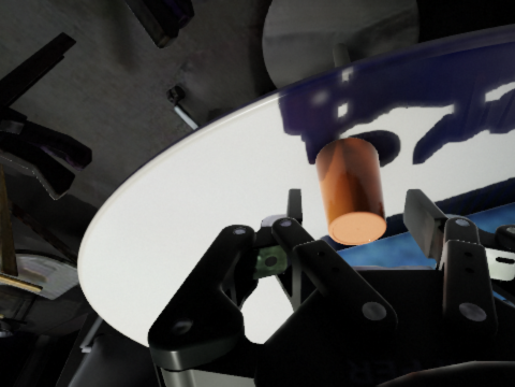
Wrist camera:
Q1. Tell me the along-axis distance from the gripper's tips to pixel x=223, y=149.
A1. Around 22 millimetres

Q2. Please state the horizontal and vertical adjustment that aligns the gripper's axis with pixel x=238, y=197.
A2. Left by 75 millimetres, then down by 17 millimetres

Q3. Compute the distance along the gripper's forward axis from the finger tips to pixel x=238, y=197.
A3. Around 41 millimetres

